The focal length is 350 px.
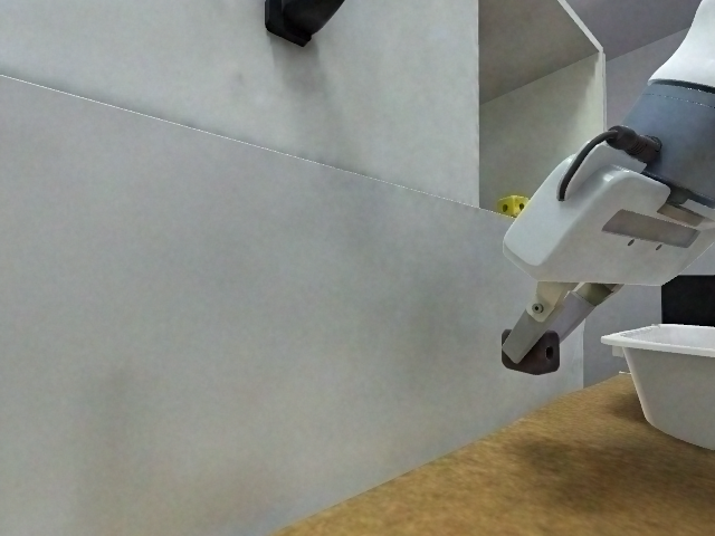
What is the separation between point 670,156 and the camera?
0.202 metres

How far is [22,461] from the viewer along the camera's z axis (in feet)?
0.506

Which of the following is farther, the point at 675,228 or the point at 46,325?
the point at 675,228

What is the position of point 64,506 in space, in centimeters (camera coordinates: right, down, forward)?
(-13.8, 11.2, 16.4)

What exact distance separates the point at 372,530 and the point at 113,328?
0.673ft

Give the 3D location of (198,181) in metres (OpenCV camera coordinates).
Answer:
(-0.088, -0.048, 0.192)

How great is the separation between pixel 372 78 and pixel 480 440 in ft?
1.210

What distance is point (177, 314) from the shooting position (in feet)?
0.621

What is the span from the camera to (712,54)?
0.189m

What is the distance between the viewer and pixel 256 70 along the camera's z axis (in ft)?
0.765

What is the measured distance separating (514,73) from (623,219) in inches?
26.02

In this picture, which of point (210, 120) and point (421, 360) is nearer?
point (210, 120)

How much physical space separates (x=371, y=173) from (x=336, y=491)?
0.821 ft

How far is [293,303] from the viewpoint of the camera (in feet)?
0.763

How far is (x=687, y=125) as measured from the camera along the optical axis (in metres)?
0.196

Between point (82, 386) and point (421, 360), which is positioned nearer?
point (82, 386)

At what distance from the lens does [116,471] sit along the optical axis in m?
0.176
